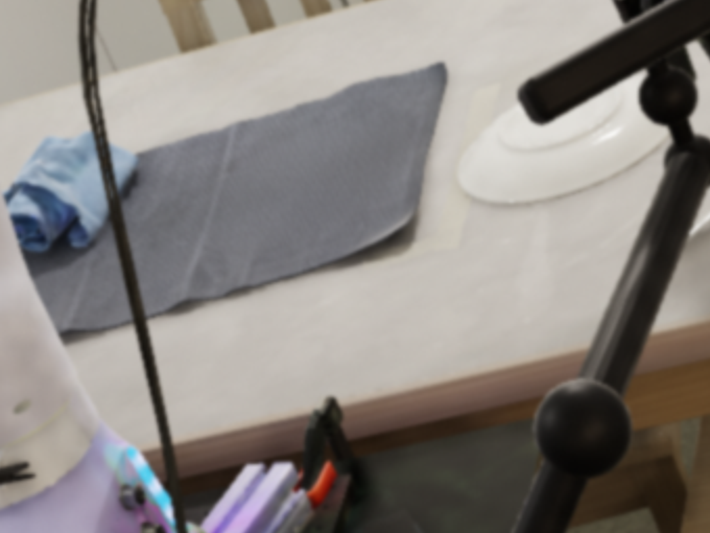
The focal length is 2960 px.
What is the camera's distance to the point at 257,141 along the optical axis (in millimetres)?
2705

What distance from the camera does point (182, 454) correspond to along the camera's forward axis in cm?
227.9

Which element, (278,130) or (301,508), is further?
(278,130)

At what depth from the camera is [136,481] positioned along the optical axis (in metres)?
2.018

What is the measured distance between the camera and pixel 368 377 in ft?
7.383

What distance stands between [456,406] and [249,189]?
480 mm

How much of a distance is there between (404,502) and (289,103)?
0.722 m

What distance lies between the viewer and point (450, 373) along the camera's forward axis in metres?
2.208

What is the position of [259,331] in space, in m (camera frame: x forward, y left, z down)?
(2.385, 0.077, 0.052)

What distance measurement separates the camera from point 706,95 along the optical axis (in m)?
2.446

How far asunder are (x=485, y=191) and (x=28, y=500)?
23.96 inches

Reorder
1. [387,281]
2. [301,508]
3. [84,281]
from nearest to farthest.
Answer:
[301,508]
[387,281]
[84,281]

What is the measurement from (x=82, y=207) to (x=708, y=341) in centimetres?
72.8

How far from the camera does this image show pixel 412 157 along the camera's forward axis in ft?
8.356

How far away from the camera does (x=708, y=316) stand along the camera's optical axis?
84.09 inches

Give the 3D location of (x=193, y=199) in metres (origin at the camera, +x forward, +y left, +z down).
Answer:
(2.650, 0.145, -0.060)

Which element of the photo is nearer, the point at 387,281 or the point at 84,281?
the point at 387,281
